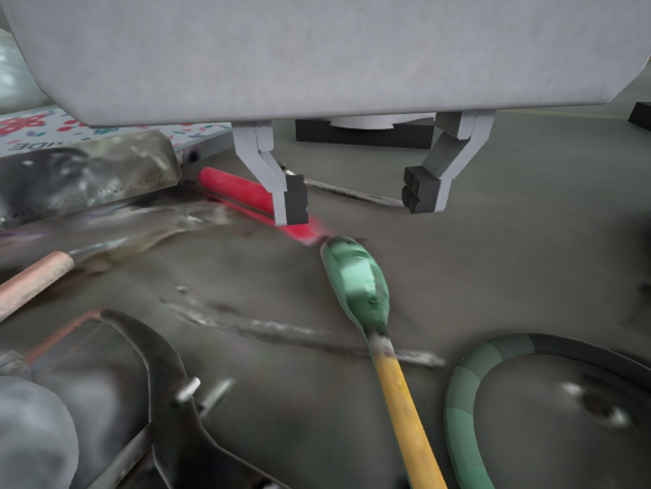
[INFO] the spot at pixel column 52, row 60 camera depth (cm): 8.4
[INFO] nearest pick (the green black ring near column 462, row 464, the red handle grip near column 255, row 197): green black ring
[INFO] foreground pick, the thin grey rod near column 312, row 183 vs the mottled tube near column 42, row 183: mottled tube
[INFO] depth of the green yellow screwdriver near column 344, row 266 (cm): 15.5
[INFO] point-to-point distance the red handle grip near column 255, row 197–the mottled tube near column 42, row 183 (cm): 12.3
